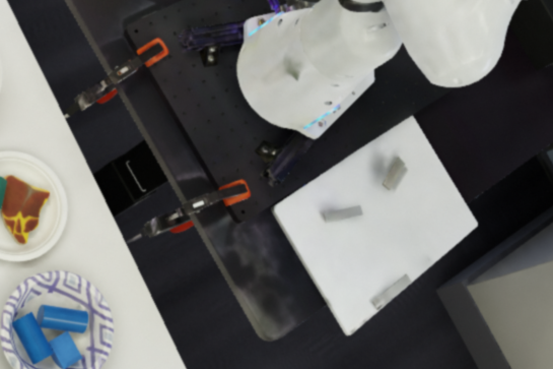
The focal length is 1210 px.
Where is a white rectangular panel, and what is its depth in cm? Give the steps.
Pixel: (411, 204)
Edge pixels: (338, 161), (414, 280)
Span in the image = √((414 − 338)² + (280 − 161)²) = 141 px
Actual span ≈ 20.0 cm
Depth = focal length × actual span / span in the image = 1210 × 20.0 / 141 = 171.6 cm
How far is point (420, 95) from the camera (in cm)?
183.4
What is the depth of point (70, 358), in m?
1.56
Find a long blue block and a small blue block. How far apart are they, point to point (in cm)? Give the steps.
Long blue block: at (54, 316), depth ≈ 155.2 cm
Small blue block: at (64, 351), depth ≈ 155.7 cm
Difference in the image plane ≈ 4.7 cm
Depth difference = 155.7 − 155.2 = 0.5 cm
Distance = √(difference in the image plane² + depth difference²) = √(4.7² + 0.5²) = 4.7 cm
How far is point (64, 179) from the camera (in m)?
1.66
